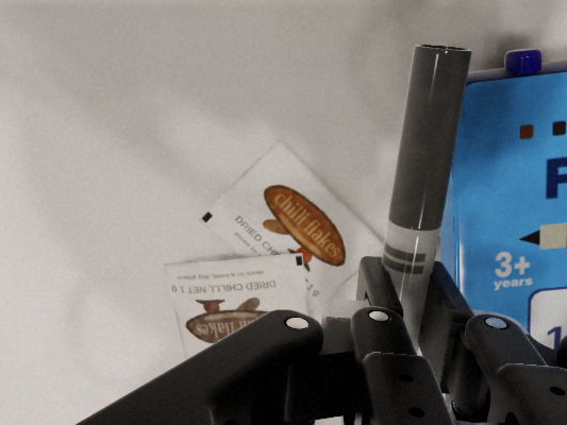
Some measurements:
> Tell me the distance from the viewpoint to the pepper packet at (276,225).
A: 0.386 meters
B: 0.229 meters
B
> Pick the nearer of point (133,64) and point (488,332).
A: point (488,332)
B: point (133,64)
A
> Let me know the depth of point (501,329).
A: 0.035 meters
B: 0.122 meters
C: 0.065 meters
B
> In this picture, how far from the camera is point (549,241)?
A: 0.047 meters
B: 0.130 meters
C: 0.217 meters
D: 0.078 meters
C
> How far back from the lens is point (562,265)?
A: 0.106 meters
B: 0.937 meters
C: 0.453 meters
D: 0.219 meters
D
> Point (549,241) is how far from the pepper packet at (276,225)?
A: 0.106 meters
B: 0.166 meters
A
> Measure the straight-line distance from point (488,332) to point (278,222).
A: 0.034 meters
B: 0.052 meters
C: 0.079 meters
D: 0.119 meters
D
